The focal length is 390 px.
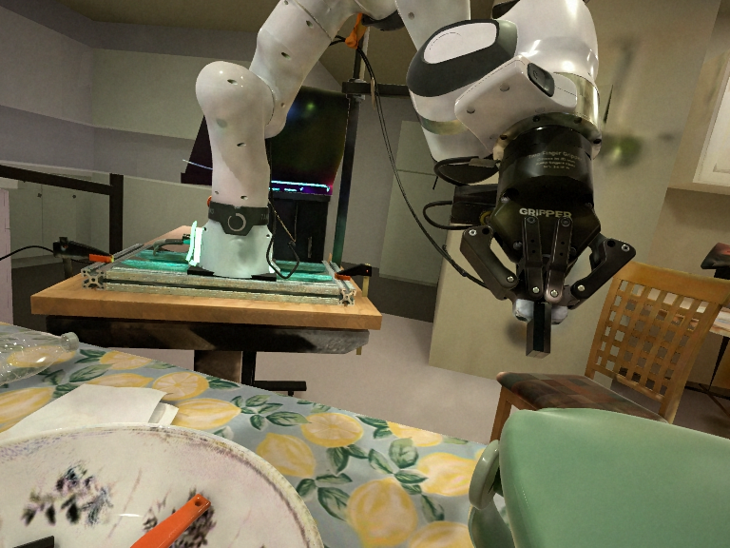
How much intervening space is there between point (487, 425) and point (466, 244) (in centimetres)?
192.4

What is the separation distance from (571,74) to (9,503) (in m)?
0.562

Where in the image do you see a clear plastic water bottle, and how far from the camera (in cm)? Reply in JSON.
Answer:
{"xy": [15, 352], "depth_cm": 48.8}

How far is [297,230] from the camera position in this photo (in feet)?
3.578

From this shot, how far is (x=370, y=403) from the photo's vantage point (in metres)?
2.023

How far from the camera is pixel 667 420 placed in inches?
54.05

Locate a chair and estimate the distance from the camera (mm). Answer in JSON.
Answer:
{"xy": [544, 385], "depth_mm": 1466}

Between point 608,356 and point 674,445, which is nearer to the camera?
point 674,445

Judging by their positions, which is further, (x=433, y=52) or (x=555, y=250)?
(x=433, y=52)

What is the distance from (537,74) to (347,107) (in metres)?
0.912

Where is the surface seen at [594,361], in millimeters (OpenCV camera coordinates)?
(973, 369, 1639)

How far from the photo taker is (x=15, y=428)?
1.365ft

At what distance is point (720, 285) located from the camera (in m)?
1.309

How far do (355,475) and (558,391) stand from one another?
1.256 m

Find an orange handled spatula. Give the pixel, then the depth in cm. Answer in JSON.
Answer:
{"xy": [174, 528], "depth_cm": 28.5}

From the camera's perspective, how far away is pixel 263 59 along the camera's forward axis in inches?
28.96

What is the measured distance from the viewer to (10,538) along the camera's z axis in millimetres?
286

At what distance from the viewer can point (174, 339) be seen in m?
0.712

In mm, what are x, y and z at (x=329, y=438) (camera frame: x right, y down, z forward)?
(-45, 206, 485)
